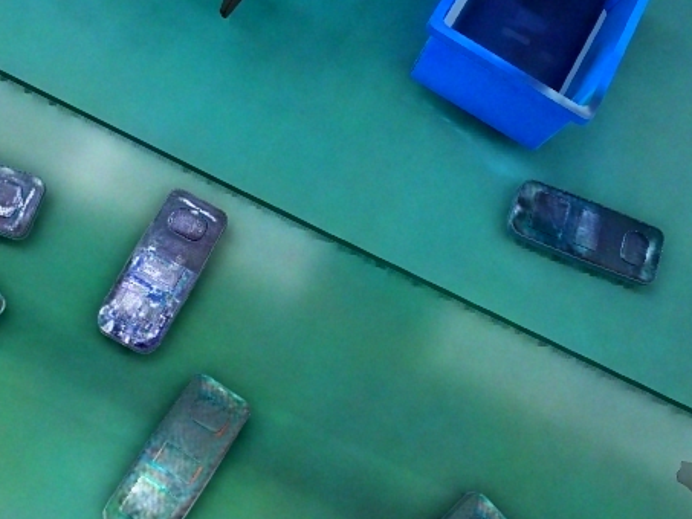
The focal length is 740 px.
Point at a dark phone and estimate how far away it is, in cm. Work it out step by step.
Pixel: (622, 234)
Edges: (511, 204), (659, 260)
Size in the image = √((659 - 511)² + (260 - 204)²) = 158 px
Real size ≈ 11.7 cm
Distance = focal length · real size / size in the image = 740 · 11.7 / 158 = 54.8 cm
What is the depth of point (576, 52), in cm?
55.6
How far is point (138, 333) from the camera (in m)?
0.498
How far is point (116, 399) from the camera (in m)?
0.499
